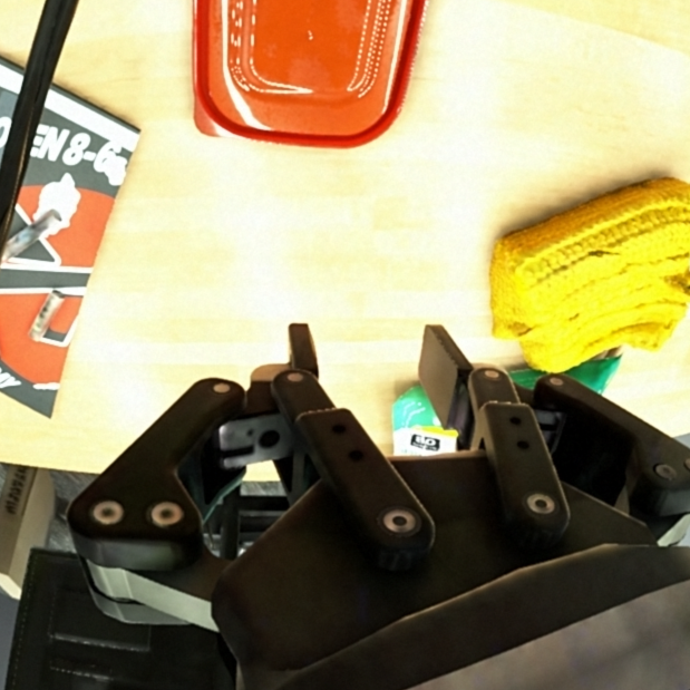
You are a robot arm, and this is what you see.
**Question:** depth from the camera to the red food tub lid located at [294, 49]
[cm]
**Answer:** about 21.2 centimeters

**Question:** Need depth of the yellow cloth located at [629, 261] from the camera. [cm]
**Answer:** about 30.5 centimeters

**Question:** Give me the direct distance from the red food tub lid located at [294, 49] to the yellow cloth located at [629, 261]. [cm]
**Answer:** about 26.6 centimeters

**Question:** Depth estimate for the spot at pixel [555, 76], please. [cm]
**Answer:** about 24.8 centimeters

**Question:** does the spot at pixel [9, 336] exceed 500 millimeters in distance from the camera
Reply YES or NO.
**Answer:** NO

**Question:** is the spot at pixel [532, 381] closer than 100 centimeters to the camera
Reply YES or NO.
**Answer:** YES

